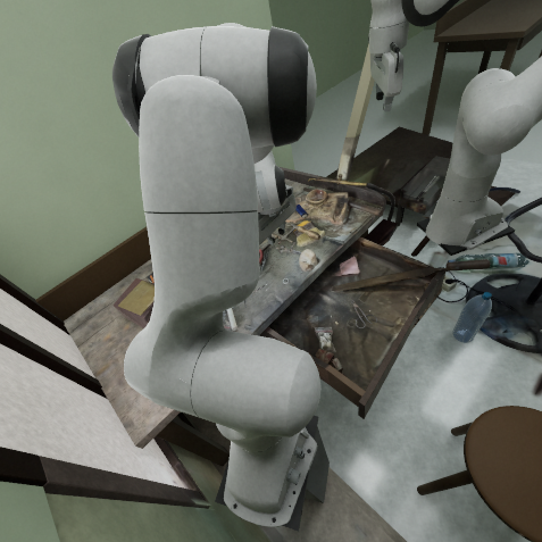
quick q: point [2, 335] under 0.3 meters from the cam?
A. Yes B. No
B
Which is farther away in this picture, the long flat brown bar at [398, 277] or the translucent plastic bottle at [477, 305]?
A. the long flat brown bar B. the translucent plastic bottle
B
how far away is point [335, 218] from the camera in this shot
A. 0.10 meters B. 0.22 meters C. 1.03 meters D. 0.48 meters
C
what's the real distance the translucent plastic bottle at [477, 305] to point [309, 221]
A. 0.82 meters B. 0.21 meters C. 0.11 meters D. 0.41 meters
A
What's the depth of point [400, 266] in this frame?
A. 0.33 meters B. 0.57 meters C. 0.96 meters D. 1.63 meters
C
From the camera, how far is point [336, 216]?
A. 0.57 meters B. 1.03 meters C. 1.86 meters
B
State how much farther from the camera point [309, 221] is than point [488, 100].
A. 0.47 meters B. 0.99 meters C. 2.11 meters D. 4.50 meters
A
